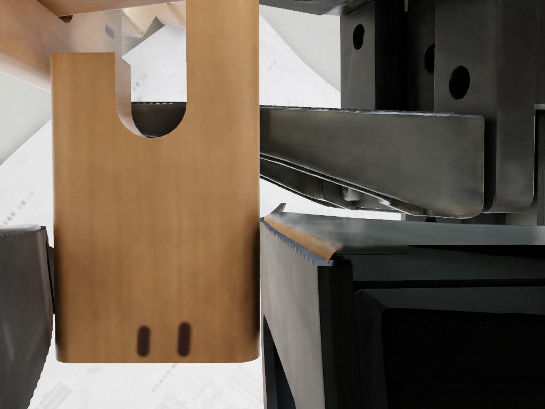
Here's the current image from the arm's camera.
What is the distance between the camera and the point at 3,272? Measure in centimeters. Around 6.4 cm.
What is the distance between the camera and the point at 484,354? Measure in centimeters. Around 2.3 cm.
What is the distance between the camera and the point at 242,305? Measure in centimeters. Around 7.6 cm.
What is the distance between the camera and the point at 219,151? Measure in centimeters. Around 7.5 cm.
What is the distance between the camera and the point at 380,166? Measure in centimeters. Around 10.8 cm.
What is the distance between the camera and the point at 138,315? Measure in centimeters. Around 7.6 cm.
